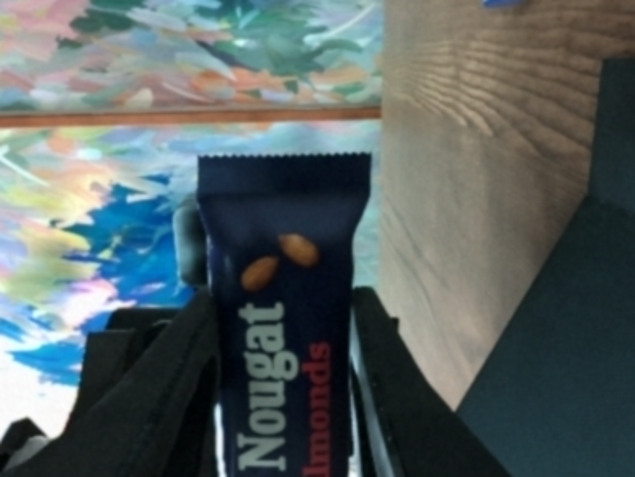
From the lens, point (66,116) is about 85.2 cm away.
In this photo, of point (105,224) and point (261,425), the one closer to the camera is point (261,425).
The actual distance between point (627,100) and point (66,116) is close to 90.1 cm.
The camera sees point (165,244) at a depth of 96.7 cm.
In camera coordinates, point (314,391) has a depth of 11.0 cm.
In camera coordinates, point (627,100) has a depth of 22.1 cm.
